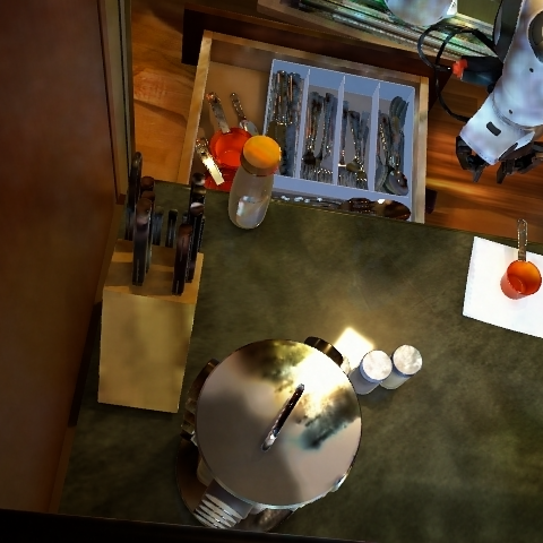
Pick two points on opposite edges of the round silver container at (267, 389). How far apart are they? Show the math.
Physical span ≈ 15.8 cm
Edges: (194, 411), (349, 470)
Apparent span = sqrt((349 - 194)^2 + (470 - 411)^2) = 166 px
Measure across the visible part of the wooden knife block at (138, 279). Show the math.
Physical span ≈ 10.5 cm
Edges: (106, 275), (198, 289)
Apparent span = sqrt((198 - 106)^2 + (289 - 275)^2) = 93 px
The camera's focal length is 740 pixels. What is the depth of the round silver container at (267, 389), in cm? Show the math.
Depth = focal length * physical span / apparent span = 740 * 15.8 / 166 = 70.4 cm
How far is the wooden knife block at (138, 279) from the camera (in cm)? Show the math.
Depth = focal length * physical span / apparent span = 740 * 10.5 / 93 = 83.5 cm
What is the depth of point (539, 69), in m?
0.849
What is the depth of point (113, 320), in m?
0.868
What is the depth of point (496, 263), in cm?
122.5
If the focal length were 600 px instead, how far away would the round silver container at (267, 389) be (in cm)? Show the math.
Depth = focal length * physical span / apparent span = 600 * 15.8 / 166 = 57.1 cm
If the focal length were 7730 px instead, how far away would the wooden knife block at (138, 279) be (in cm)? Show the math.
Depth = focal length * physical span / apparent span = 7730 * 10.5 / 93 = 872.7 cm
